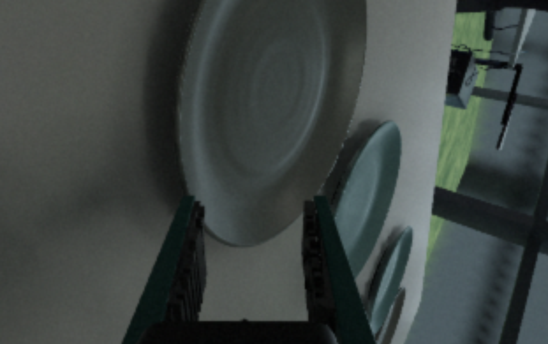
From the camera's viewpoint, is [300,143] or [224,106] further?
[300,143]

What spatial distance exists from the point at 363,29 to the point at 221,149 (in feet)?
0.469

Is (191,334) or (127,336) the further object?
(127,336)

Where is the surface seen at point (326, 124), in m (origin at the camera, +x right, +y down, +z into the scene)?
(0.038, -0.036, 0.286)

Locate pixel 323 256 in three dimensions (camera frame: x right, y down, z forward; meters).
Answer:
(0.013, 0.022, 0.109)

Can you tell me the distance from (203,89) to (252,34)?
0.134 feet

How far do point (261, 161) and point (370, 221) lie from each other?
0.915 feet

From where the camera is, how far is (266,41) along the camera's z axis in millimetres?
200

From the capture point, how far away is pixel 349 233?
16.84 inches

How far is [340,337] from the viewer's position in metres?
0.088

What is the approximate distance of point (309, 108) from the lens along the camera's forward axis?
0.860ft

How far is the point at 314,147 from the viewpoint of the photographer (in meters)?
0.282

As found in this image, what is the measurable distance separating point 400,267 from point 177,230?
68.3 cm

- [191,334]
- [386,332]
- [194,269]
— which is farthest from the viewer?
[386,332]

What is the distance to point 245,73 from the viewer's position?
0.194 metres

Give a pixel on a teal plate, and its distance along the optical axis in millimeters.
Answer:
(399, 260), 722 millimeters

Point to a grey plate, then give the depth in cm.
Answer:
[309,29], 23.1 cm

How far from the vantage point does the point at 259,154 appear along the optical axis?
22.8cm

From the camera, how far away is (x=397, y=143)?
1.445 ft
